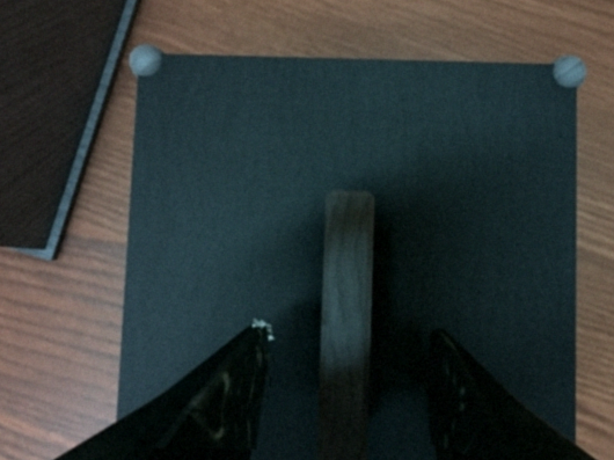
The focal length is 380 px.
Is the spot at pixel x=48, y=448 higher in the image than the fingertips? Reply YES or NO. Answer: NO.
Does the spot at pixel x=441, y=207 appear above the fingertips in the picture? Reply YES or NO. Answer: YES.
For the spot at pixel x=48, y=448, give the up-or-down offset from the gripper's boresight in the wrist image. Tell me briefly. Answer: It's 14.5 cm down.
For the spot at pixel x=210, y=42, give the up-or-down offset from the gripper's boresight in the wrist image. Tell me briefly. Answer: It's 6.6 cm up.
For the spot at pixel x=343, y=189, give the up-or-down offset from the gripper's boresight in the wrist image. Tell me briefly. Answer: It's 2.7 cm up.
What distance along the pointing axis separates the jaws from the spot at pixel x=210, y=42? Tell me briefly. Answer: About 18.2 cm, forward only.
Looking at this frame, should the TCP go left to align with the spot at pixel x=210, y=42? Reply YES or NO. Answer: YES
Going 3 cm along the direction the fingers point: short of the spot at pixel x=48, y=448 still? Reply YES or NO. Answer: YES
